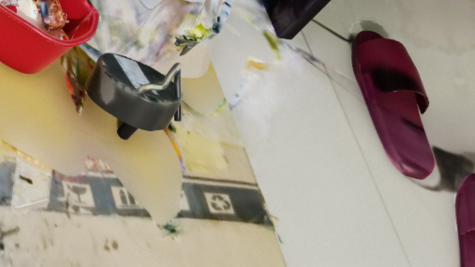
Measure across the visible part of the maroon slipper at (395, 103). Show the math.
Physical span: about 9.1 cm
Edge pixels: (370, 113), (426, 92)
Apparent span = sqrt((426 - 370)^2 + (113 - 92)^2) = 60 px
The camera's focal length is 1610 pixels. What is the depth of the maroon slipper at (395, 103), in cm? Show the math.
Distance = focal length * physical span / apparent span = 1610 * 9.1 / 60 = 244.2 cm
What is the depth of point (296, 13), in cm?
235.5
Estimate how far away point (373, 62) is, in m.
2.41
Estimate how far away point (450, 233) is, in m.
2.30
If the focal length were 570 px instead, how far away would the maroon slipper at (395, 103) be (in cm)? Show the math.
Distance = focal length * physical span / apparent span = 570 * 9.1 / 60 = 86.5 cm
